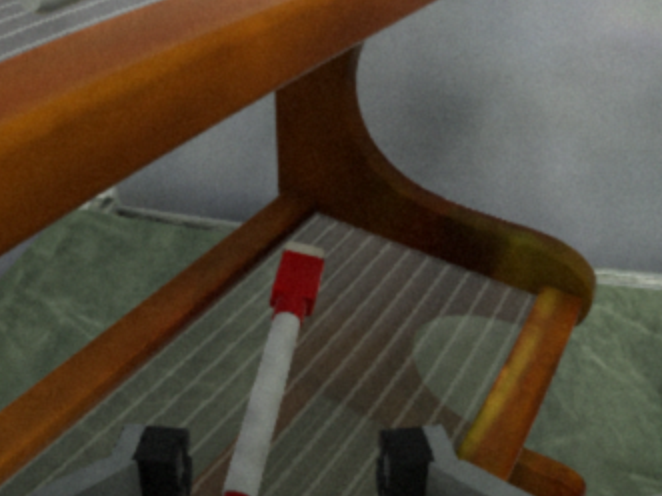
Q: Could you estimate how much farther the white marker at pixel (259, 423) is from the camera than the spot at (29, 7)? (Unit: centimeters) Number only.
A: 9.3
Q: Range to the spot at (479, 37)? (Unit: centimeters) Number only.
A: 43.8
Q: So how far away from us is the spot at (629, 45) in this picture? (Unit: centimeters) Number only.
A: 41.6
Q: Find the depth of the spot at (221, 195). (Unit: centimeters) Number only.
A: 58.0
